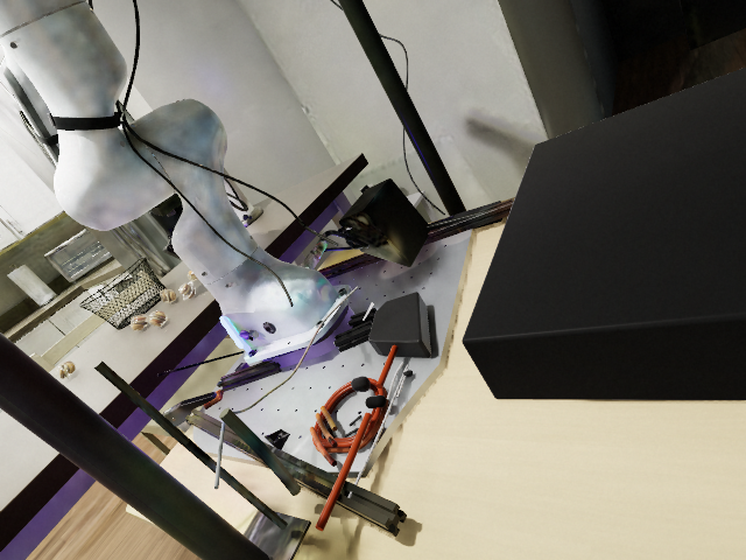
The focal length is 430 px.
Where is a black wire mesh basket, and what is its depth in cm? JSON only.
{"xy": [122, 326], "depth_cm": 111.7}
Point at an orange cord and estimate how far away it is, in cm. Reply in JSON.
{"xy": [368, 431], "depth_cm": 46.9}
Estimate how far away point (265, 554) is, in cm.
42.6
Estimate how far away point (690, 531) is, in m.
0.276
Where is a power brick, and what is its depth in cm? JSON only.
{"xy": [394, 324], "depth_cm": 57.8}
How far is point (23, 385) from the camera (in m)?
0.300
